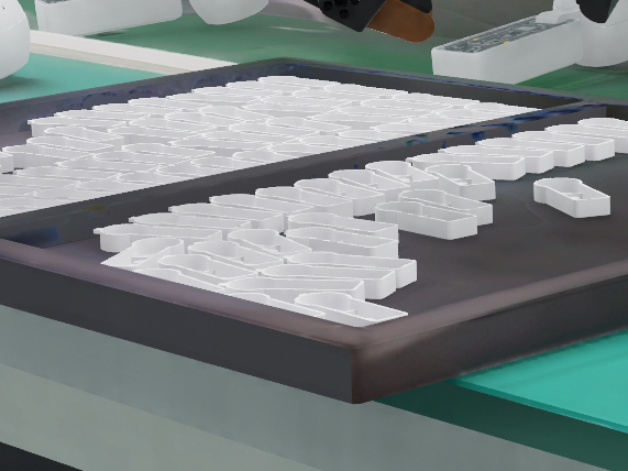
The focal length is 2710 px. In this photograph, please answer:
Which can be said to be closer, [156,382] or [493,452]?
[493,452]

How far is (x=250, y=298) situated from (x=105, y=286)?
0.185 feet

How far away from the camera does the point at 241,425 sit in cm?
110.7

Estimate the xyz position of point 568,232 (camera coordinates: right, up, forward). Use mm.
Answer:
(109, 1, 1163)

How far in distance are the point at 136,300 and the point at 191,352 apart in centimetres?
3.6

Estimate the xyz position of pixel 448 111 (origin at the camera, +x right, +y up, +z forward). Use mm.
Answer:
(71, 65, 1427)

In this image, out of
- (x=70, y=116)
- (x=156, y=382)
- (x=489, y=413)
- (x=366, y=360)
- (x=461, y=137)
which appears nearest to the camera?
(x=366, y=360)

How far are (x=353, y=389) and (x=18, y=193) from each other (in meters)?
0.37

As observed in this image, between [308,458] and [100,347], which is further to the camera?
[100,347]

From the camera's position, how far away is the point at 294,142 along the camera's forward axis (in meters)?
1.36

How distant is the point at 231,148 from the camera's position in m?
1.34

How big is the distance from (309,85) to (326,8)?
403 mm

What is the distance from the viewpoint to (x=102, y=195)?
1248 mm

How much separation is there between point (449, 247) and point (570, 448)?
197 millimetres

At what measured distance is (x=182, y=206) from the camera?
3.968ft

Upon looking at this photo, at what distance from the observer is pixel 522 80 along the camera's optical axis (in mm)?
1646

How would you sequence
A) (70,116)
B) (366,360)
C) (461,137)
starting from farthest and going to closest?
(70,116), (461,137), (366,360)

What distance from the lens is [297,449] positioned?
1.08 metres

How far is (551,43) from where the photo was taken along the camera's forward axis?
1.66 metres

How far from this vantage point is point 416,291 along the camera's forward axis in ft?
3.51

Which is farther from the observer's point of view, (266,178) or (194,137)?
(194,137)

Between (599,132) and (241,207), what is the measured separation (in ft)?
0.77

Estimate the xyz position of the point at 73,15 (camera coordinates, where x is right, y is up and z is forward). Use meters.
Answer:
(-0.172, 0.156, 1.928)
